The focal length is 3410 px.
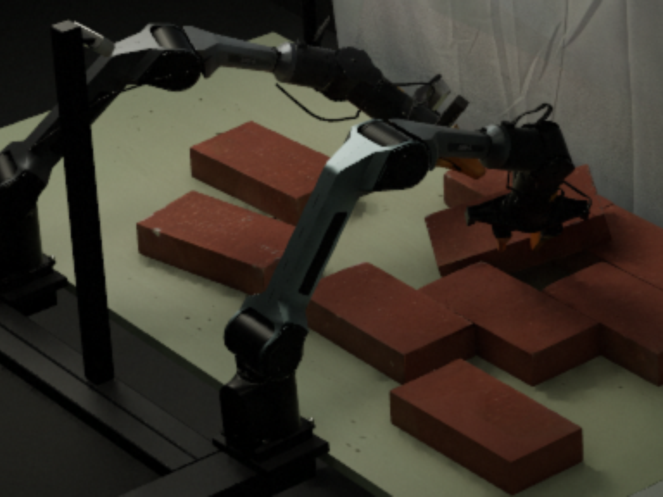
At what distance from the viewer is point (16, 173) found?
15.172 feet

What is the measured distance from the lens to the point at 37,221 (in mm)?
4688

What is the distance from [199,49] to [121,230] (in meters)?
0.375

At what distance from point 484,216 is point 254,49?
41.5 centimetres

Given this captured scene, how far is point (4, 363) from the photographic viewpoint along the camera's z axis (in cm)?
456.7

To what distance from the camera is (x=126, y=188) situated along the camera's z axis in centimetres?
498.1

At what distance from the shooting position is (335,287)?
180.59 inches

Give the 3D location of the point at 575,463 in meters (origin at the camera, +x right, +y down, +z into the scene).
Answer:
(0.305, 0.268, 4.251)

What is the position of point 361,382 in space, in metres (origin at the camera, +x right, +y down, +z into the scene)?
(0.039, 0.175, 4.459)

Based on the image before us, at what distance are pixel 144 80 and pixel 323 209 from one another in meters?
0.503

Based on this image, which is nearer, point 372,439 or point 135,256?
point 372,439

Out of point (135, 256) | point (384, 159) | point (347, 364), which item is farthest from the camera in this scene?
point (135, 256)

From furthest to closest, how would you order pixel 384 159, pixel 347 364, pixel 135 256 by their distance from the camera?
pixel 135 256 → pixel 347 364 → pixel 384 159

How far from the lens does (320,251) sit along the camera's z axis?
13.825 ft

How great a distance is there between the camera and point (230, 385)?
4.237m

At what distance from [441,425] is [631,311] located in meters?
0.364

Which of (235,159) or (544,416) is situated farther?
(235,159)

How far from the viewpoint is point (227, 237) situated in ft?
15.500

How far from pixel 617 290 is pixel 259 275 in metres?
0.491

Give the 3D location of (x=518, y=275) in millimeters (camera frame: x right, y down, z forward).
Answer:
(258, 37, 4691)

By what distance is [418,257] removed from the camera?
15.584ft

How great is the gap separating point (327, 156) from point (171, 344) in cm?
49.0

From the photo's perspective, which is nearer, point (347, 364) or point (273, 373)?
point (273, 373)
